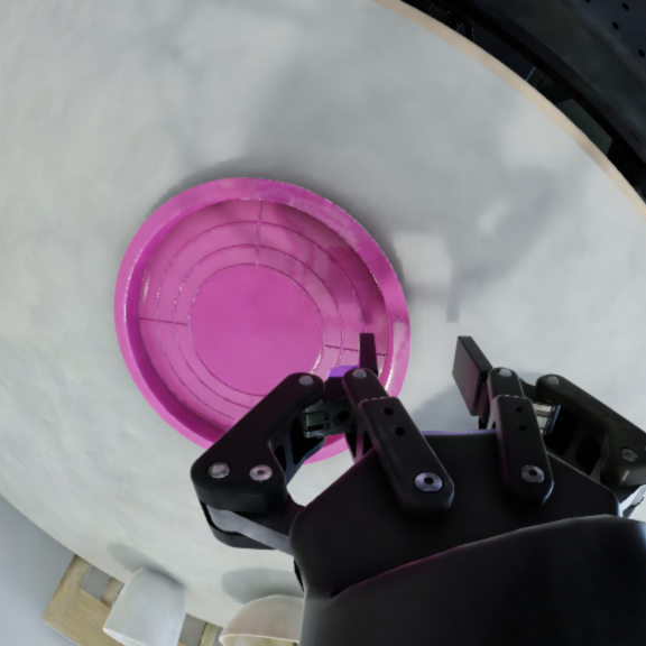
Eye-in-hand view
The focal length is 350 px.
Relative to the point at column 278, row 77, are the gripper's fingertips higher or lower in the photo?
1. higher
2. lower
2. lower
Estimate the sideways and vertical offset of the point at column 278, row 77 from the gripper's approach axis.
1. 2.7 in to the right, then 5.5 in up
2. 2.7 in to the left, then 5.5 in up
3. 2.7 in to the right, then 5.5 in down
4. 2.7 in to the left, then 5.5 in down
2. 2.7 in to the left, then 5.5 in up
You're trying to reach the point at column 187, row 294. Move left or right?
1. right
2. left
2. left
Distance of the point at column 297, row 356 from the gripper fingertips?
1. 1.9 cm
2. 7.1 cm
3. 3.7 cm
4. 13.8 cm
2. 7.1 cm
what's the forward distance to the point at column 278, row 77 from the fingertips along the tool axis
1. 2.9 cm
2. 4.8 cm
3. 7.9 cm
1. 2.9 cm
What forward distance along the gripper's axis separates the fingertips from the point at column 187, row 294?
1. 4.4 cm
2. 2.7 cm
2. 2.7 cm
